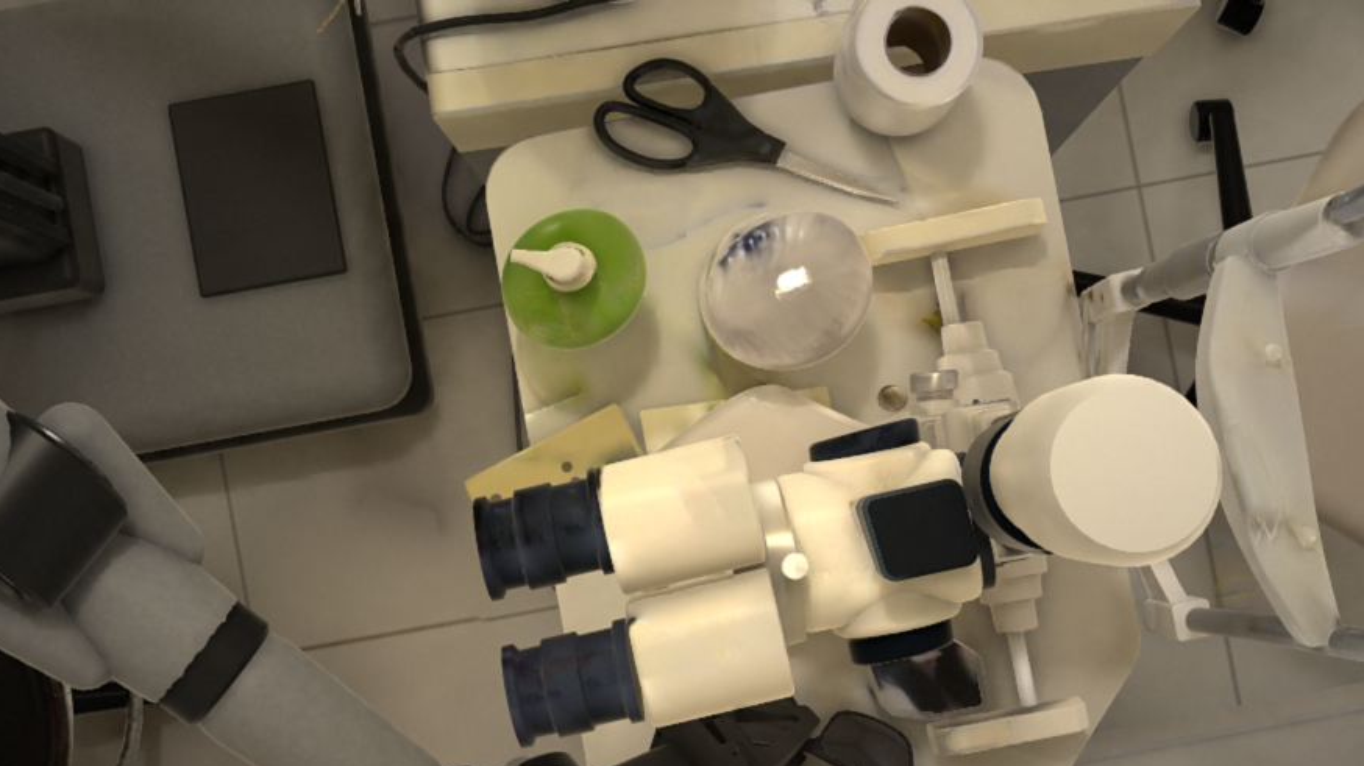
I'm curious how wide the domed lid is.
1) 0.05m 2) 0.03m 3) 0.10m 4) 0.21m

3)

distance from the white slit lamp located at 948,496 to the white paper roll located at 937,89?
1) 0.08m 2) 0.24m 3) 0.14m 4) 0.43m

4)

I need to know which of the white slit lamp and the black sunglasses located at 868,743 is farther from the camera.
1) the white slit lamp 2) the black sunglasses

2)

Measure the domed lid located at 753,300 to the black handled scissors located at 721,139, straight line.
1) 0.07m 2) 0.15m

2)

